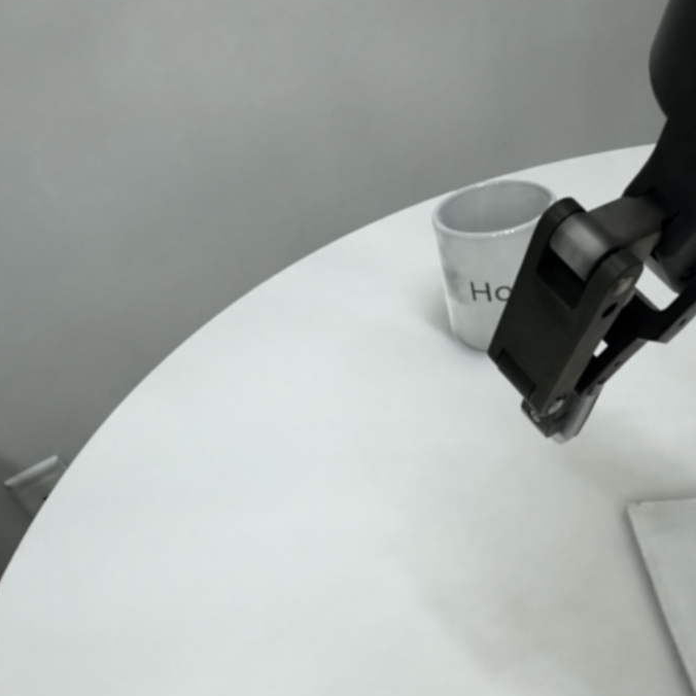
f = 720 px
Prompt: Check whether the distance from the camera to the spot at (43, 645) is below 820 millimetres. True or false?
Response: True

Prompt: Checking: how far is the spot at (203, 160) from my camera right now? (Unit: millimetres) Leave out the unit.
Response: 871

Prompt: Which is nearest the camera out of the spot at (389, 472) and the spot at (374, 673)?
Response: spot at (374, 673)

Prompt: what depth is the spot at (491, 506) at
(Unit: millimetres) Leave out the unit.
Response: 393

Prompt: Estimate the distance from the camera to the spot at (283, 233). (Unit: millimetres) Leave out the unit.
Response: 956

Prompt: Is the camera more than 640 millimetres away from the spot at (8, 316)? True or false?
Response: True

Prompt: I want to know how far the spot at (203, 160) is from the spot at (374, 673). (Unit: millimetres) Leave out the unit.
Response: 680

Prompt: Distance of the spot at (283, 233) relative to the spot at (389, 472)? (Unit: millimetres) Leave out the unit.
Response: 577

